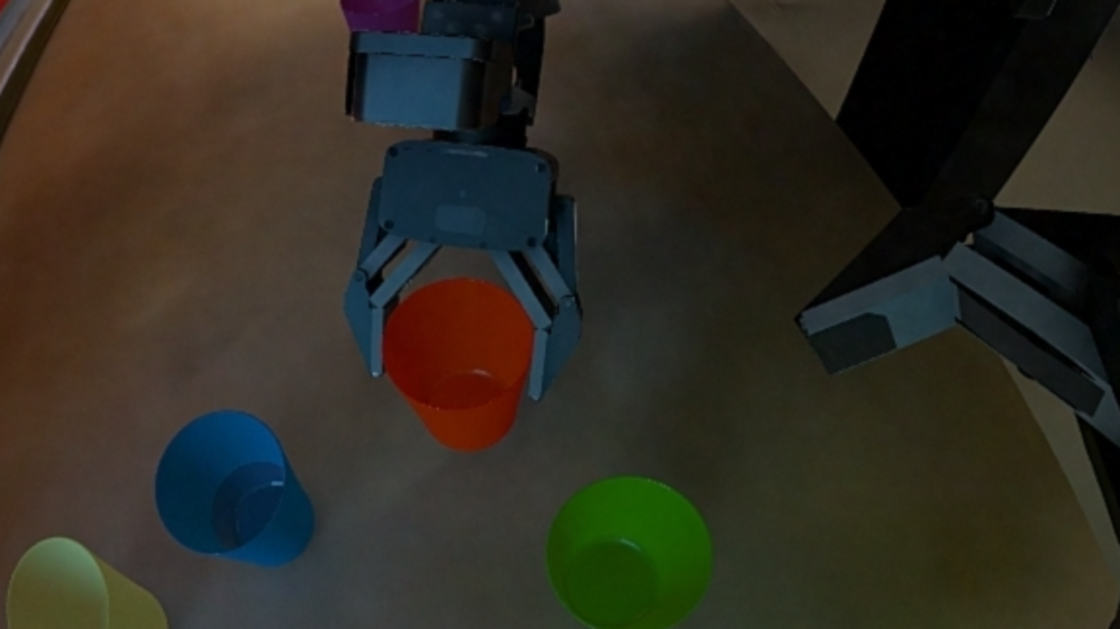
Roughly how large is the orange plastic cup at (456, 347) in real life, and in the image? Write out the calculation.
Actual span ≈ 9.0 cm
Endpoints: (432, 434), (476, 279)
Apparent span = √((476 − 432)² + (434 − 279)²) = 161 px
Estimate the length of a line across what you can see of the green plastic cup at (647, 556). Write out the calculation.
Actual span ≈ 8.0 cm
Endpoints: (545, 556), (712, 556)
Apparent span = 712 − 545 = 167 px
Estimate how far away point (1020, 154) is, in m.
0.578
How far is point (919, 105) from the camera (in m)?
0.534
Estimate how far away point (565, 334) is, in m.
0.314
